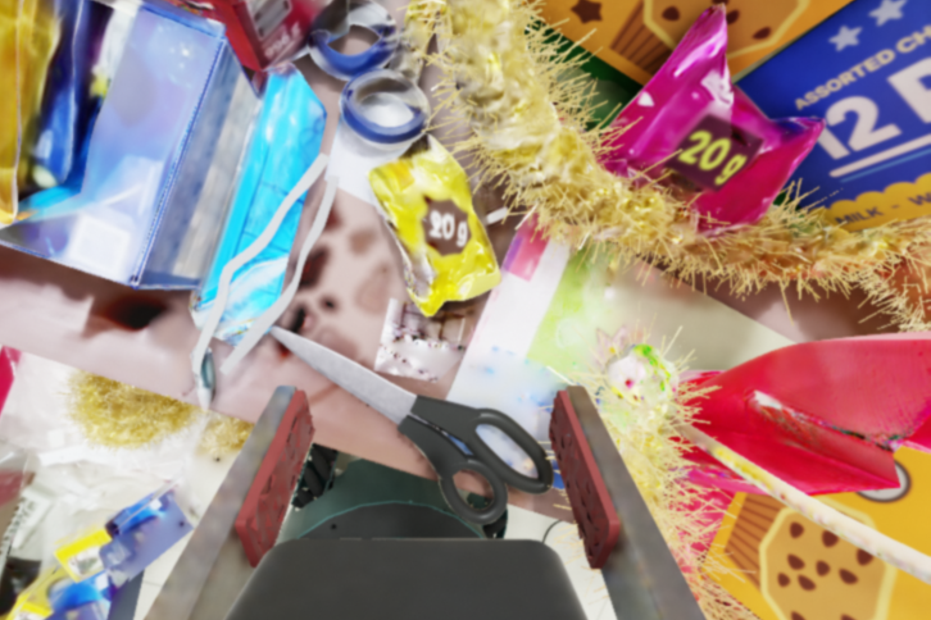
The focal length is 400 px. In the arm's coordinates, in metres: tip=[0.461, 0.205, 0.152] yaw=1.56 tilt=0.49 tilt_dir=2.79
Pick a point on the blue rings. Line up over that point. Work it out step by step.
Blue rings: at (363, 67)
Spot straight below the gripper: (398, 353)
Offset right in the image: about -0.017 m
Offset up in the image: about 0.143 m
Image right, in the arm's axes = (cos(yaw), sin(yaw)) = (cos(1.56), sin(1.56)) = (0.011, 1.000)
Image up, in the arm's axes = (-sin(yaw), cos(yaw)) = (-1.000, 0.011)
Move = offset right * image right + offset up * image up = -0.017 * (0.011, 1.000) + 0.143 * (-1.000, 0.011) = (-0.143, -0.015) m
Goal = tip + move = (0.461, 0.205) + (-0.143, -0.015) = (0.318, 0.190) m
Length of the move = sqrt((-0.143)^2 + (-0.015)^2) = 0.144 m
Lined up before moving (within 0.02 m)? 0.144 >= 0.02, so no
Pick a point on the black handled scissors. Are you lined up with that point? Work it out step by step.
Black handled scissors: at (373, 391)
Spot straight below the gripper: (398, 353)
Offset right in the image: about -0.015 m
Offset up in the image: about -0.019 m
Image right, in the arm's axes = (cos(yaw), sin(yaw)) = (cos(1.56), sin(1.56)) = (0.011, 1.000)
Image up, in the arm's axes = (-sin(yaw), cos(yaw)) = (-1.000, 0.011)
Move = offset right * image right + offset up * image up = -0.015 * (0.011, 1.000) + (-0.019) * (-1.000, 0.011) = (0.019, -0.015) m
Goal = tip + move = (0.461, 0.205) + (0.019, -0.015) = (0.480, 0.190) m
Length of the move = sqrt(0.019^2 + (-0.015)^2) = 0.024 m
Lined up (within 0.02 m)? 0.024 >= 0.02, so no
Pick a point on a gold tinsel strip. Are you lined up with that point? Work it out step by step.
Gold tinsel strip: at (634, 425)
Spot straight below the gripper: (398, 353)
Offset right in the image: about 0.095 m
Offset up in the image: about -0.023 m
Image right, in the arm's axes = (cos(yaw), sin(yaw)) = (cos(1.56), sin(1.56)) = (0.011, 1.000)
Image up, in the arm's axes = (-sin(yaw), cos(yaw)) = (-1.000, 0.011)
Move = offset right * image right + offset up * image up = 0.095 * (0.011, 1.000) + (-0.023) * (-1.000, 0.011) = (0.024, 0.095) m
Goal = tip + move = (0.461, 0.205) + (0.024, 0.095) = (0.485, 0.300) m
Length of the move = sqrt(0.024^2 + 0.095^2) = 0.098 m
Lined up (within 0.02 m)? 0.098 >= 0.02, so no
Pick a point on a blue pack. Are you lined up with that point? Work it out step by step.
Blue pack: at (300, 121)
Spot straight below the gripper: (398, 353)
Offset right in the image: about -0.048 m
Offset up in the image: about 0.118 m
Image right, in the arm's axes = (cos(yaw), sin(yaw)) = (cos(1.56), sin(1.56)) = (0.011, 1.000)
Image up, in the arm's axes = (-sin(yaw), cos(yaw)) = (-1.000, 0.011)
Move = offset right * image right + offset up * image up = -0.048 * (0.011, 1.000) + 0.118 * (-1.000, 0.011) = (-0.119, -0.047) m
Goal = tip + move = (0.461, 0.205) + (-0.119, -0.047) = (0.342, 0.158) m
Length of the move = sqrt((-0.119)^2 + (-0.047)^2) = 0.128 m
Lined up (within 0.02 m)? 0.128 >= 0.02, so no
